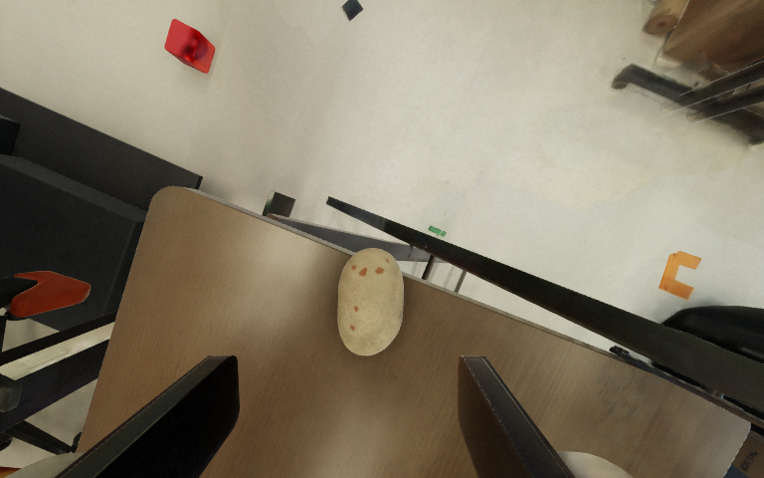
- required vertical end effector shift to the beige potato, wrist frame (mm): up by 4
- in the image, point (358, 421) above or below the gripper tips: below
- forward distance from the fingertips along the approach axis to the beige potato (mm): 48
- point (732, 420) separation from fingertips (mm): 289
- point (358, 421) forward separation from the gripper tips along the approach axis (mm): 88
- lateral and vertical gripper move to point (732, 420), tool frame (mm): right by 260, then down by 94
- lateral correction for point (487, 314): right
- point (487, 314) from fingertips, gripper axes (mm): right by 84, then down by 17, then forward by 87
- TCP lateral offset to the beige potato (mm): right by 7
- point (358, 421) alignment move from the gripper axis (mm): left by 6, then down by 97
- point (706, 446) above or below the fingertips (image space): below
